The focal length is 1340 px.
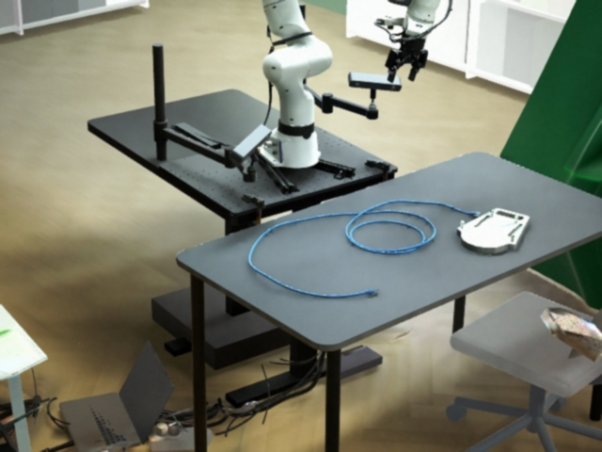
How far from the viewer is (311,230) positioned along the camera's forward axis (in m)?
4.049

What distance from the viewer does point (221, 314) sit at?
4.902 meters

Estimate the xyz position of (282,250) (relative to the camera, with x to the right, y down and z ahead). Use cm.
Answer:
(-5.4, 7.3, 391.9)

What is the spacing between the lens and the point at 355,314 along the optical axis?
140.74 inches

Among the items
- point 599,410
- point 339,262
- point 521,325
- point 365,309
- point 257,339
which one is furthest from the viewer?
point 257,339

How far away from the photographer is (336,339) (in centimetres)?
345.8

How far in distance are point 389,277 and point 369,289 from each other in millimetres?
97

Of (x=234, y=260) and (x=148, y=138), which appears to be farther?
(x=148, y=138)

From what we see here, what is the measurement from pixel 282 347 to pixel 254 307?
1.273 meters

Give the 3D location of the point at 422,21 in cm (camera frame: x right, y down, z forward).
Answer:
(36.1, -60.6, 396.1)

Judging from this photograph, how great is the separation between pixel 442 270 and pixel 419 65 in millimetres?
678

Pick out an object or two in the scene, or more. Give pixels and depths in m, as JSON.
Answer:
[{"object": "blue cable", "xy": [377, 251], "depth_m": 3.907}, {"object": "gray chair", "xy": [553, 347], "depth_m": 4.034}]

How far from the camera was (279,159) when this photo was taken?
14.234 feet

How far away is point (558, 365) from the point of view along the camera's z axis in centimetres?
393.6

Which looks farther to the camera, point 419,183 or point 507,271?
point 419,183

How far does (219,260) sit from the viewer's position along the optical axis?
3860mm

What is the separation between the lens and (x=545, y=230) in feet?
13.338

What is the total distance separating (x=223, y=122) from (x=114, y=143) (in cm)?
41.3
